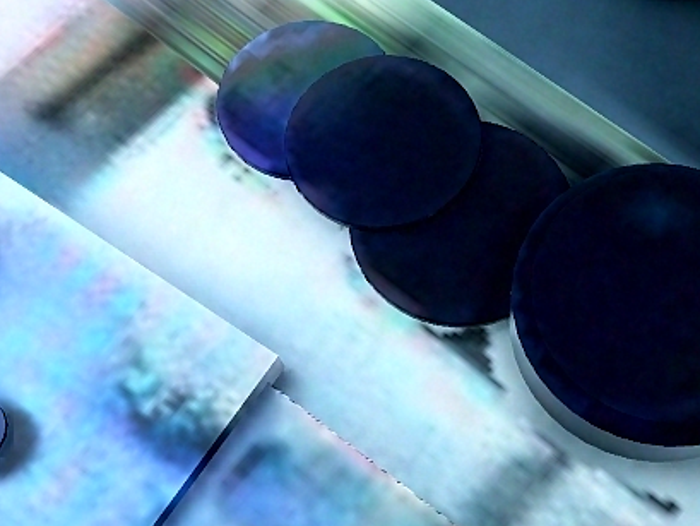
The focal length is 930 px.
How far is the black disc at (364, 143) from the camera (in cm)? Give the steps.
True size ≈ 4.4 cm
Edge pixels: (284, 143), (482, 143)
Size in the image = 482 − 284 = 198 px
Depth = focal length × true size / size in the image = 930 × 4.4 / 198 = 20.7 cm
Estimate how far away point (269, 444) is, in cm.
18.3
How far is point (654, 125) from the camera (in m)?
0.238
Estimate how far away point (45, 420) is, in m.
0.181
